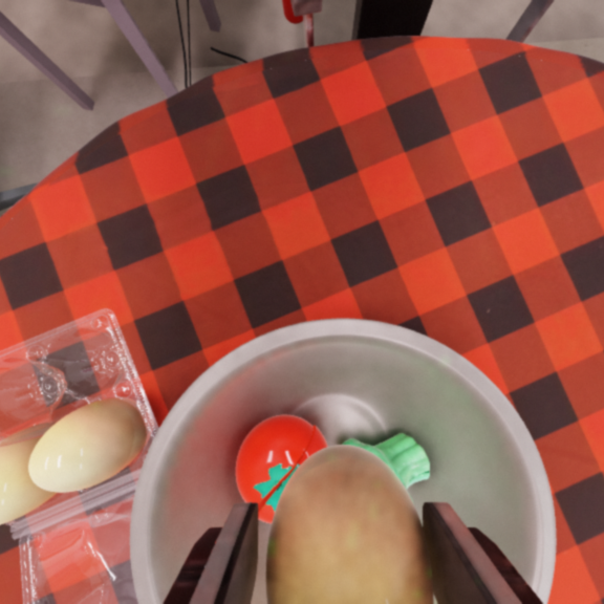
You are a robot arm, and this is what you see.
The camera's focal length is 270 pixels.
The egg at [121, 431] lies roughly fourteen centimetres from the fingertips.
